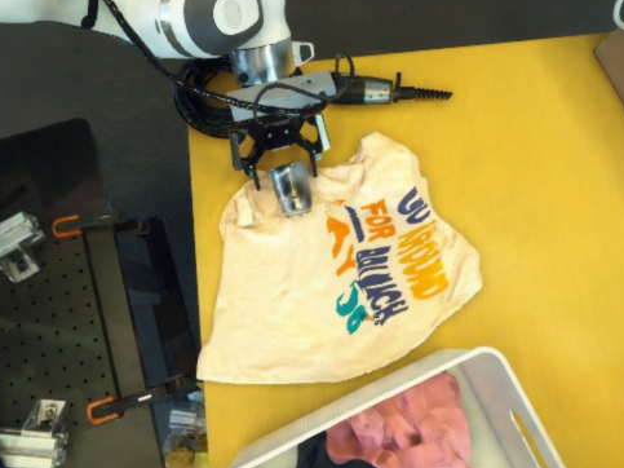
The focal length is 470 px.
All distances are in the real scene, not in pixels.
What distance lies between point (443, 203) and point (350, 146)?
0.586 feet

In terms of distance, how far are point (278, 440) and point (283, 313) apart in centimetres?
18.6

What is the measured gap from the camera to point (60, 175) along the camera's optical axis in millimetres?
707

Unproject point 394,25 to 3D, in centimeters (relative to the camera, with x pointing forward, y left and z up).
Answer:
(172.6, -29.8, 76.0)

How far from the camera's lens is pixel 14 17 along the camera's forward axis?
0.39m

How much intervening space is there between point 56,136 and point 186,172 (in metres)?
0.88

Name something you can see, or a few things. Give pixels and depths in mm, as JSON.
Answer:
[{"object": "steel cup", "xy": [297, 186], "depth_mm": 711}]

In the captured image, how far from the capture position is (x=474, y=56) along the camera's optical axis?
33.05 inches

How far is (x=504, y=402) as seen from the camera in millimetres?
641

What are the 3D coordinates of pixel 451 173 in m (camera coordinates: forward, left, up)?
(0.799, -0.230, 0.100)

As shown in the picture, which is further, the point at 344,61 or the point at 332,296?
the point at 344,61

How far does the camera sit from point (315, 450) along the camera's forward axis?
0.68 meters

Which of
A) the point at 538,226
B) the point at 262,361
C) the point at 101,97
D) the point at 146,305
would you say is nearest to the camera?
the point at 262,361

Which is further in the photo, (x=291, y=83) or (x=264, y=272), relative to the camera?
(x=264, y=272)

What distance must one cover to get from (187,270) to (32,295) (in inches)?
34.32

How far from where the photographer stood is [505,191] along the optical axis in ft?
2.62

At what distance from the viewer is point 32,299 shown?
66.1 centimetres

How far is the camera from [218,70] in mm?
805
